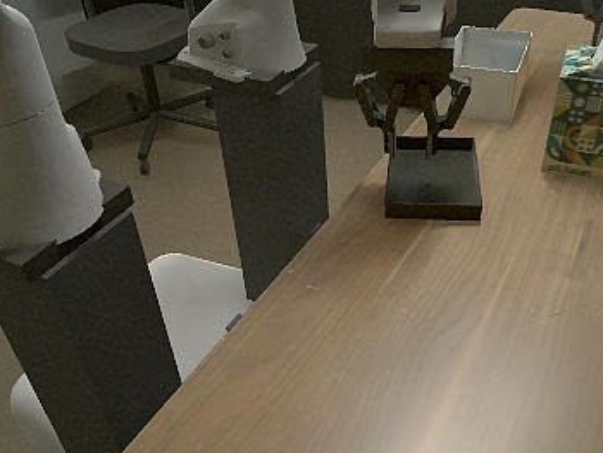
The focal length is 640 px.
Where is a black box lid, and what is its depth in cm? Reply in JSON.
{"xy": [443, 195], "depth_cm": 78.7}
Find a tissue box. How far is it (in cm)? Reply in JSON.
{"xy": [602, 148], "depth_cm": 77.8}
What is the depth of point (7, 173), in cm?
66.0
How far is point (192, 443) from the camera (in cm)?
52.4
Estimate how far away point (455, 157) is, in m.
0.856
